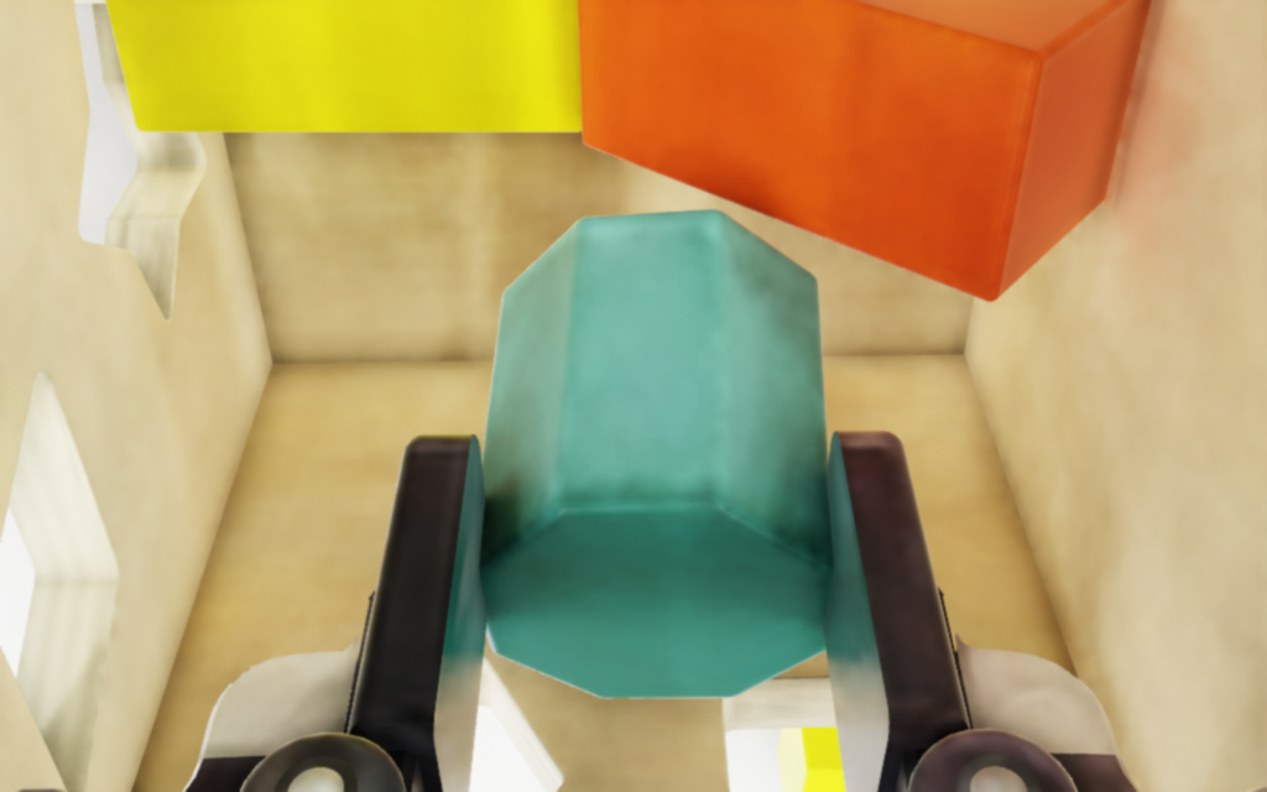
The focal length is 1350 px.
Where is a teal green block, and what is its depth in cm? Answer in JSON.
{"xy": [615, 587], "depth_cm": 13.6}
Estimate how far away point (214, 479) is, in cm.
20.0
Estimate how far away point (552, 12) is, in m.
0.165
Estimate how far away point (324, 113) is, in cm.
17.3
